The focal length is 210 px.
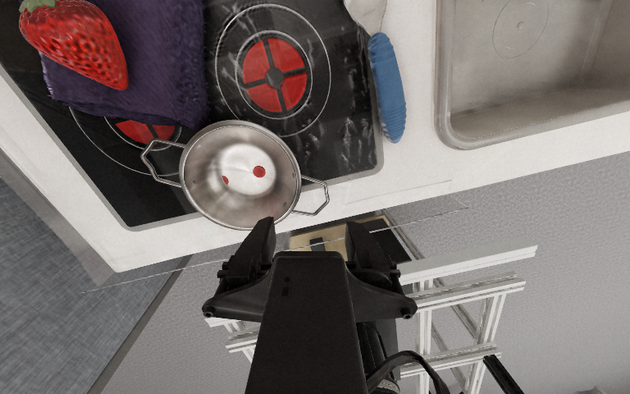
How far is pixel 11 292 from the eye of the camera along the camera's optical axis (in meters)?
0.22

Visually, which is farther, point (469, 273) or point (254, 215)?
point (469, 273)

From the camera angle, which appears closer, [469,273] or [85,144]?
[85,144]

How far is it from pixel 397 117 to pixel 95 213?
1.010 ft

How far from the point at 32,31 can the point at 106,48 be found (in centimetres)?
2.7

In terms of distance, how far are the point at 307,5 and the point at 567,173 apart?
1.46 meters

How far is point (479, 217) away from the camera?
3.441 ft

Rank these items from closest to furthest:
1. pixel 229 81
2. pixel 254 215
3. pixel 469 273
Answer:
pixel 229 81 < pixel 254 215 < pixel 469 273

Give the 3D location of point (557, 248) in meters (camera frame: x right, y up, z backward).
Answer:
(1.399, -0.296, -1.187)

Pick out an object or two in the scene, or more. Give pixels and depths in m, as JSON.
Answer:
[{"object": "blue handled spoon", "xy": [392, 110], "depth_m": 0.169}, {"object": "silver metal bowl", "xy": [254, 144], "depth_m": 0.183}, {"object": "strawberry", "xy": [71, 34], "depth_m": 0.108}]

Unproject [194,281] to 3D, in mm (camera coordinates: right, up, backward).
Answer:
(-650, -451, -1104)

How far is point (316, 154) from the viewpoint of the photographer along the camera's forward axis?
0.20 m

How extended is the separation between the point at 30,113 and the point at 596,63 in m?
0.56

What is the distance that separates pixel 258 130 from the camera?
0.506ft

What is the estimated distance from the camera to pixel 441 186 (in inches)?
8.84

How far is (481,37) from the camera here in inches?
8.68

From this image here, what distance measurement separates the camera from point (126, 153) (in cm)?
18.3

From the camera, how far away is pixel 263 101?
17.2cm
